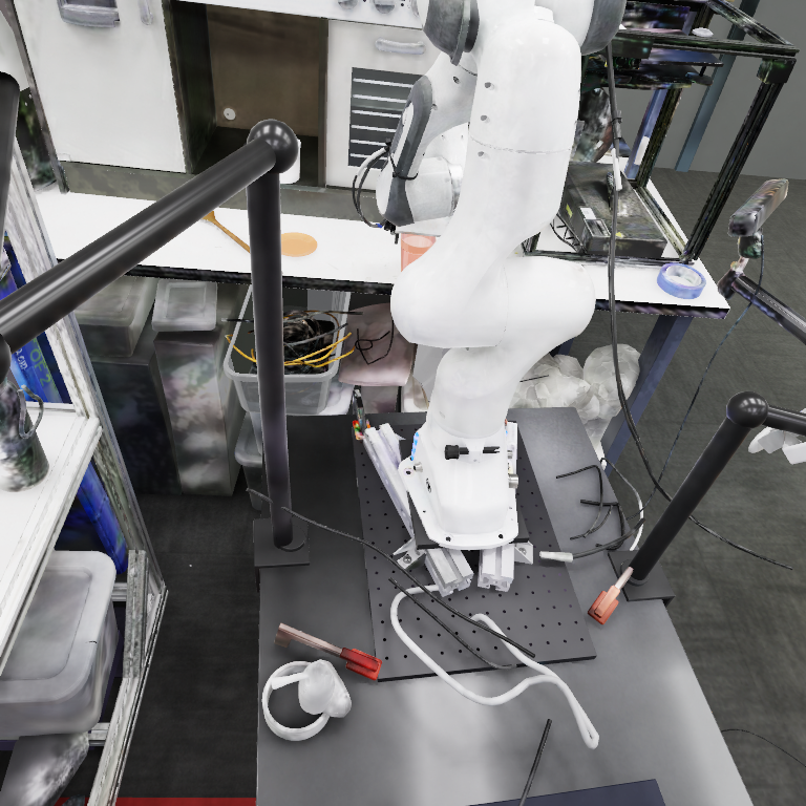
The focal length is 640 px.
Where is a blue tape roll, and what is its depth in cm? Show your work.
Pixel: (699, 281)
Edge pixels: (660, 270), (701, 291)
Apparent size = √((701 − 660)² + (291 − 270)²) = 46 px
True size ≈ 10.0 cm
Depth = focal length × true size ÷ apparent size = 640 × 10.0 ÷ 46 = 139.1 cm
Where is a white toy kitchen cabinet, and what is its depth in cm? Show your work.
Pixel: (82, 57)
Edge pixels: (39, 95), (171, 76)
Apparent size = √((171 − 39)² + (95 − 76)²) = 133 px
True size ≈ 28.4 cm
Depth = focal length × true size ÷ apparent size = 640 × 28.4 ÷ 133 = 136.7 cm
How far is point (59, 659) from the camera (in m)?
1.24
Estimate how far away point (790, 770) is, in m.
1.58
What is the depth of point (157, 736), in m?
1.49
